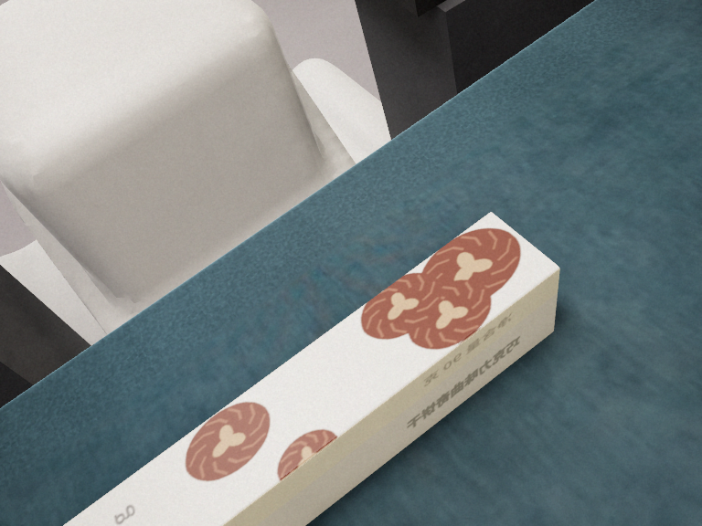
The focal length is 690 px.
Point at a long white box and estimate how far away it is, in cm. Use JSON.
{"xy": [408, 369], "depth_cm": 25.4}
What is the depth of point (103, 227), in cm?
47.7
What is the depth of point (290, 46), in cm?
167.6
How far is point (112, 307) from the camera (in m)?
0.545
